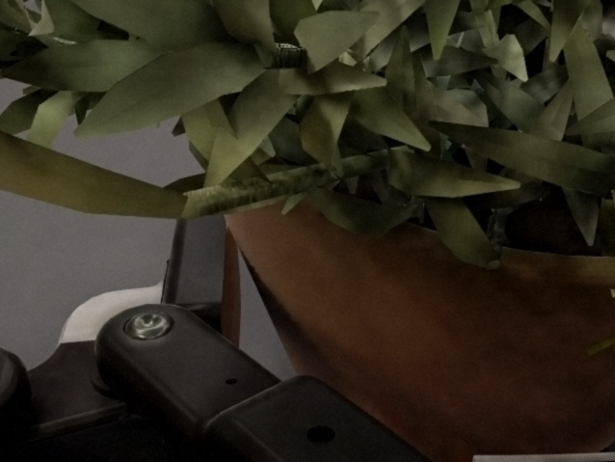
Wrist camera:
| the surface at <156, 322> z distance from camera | 12 cm. |
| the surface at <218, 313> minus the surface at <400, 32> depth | 4 cm. |
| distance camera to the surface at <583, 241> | 10 cm. |
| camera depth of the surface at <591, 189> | 8 cm. |
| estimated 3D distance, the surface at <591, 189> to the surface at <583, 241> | 3 cm. |
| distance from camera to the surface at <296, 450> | 9 cm. |
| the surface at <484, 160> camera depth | 9 cm. |
